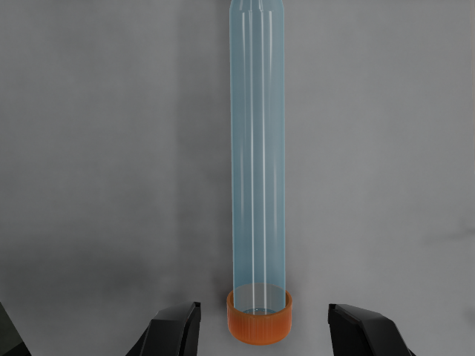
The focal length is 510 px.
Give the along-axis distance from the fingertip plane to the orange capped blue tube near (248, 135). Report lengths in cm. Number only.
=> 1.4
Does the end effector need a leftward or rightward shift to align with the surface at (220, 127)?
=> left
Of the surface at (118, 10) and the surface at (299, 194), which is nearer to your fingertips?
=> surface at (299, 194)
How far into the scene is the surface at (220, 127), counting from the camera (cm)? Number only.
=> 15.5
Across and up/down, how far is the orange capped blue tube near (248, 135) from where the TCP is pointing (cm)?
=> 0.3 left; 4.5 up
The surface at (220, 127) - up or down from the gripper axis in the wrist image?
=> up
